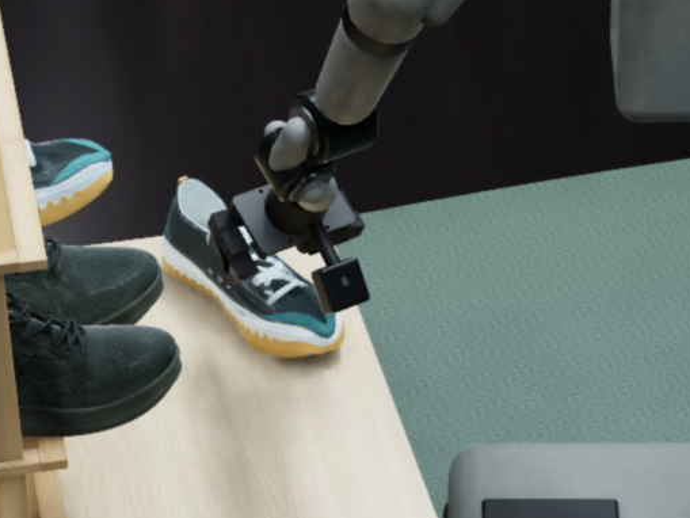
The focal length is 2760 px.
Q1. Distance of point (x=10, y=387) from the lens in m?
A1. About 2.13 m

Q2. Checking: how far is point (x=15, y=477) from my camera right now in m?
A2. About 2.17 m

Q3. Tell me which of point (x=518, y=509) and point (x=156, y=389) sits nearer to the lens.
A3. Point (x=156, y=389)

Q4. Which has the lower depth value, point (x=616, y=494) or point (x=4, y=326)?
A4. Point (x=4, y=326)

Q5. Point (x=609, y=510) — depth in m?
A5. About 3.02 m

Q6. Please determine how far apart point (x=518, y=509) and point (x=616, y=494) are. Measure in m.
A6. About 0.11 m

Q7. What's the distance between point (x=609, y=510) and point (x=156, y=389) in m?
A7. About 0.94 m

